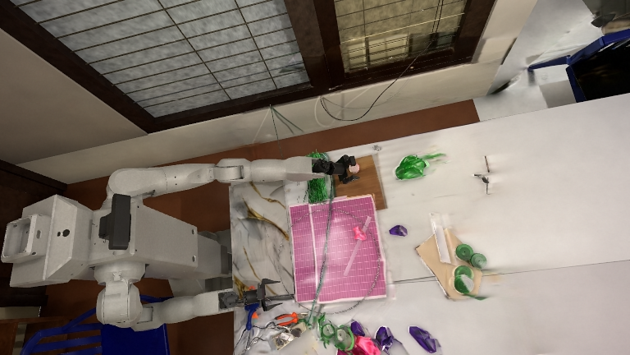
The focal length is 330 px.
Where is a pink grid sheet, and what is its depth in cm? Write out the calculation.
Pixel: (335, 288)
Edge pixels: (344, 198), (352, 300)
Size in the image = √((352 − 344)² + (300 − 198)²) = 102 px
Real size ≈ 48.5 cm
Depth = focal length × real size ÷ size in the image = 330 × 48.5 ÷ 102 = 156.9 cm
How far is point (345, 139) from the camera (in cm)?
257.4
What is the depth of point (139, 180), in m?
1.279
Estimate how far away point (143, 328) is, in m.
1.445
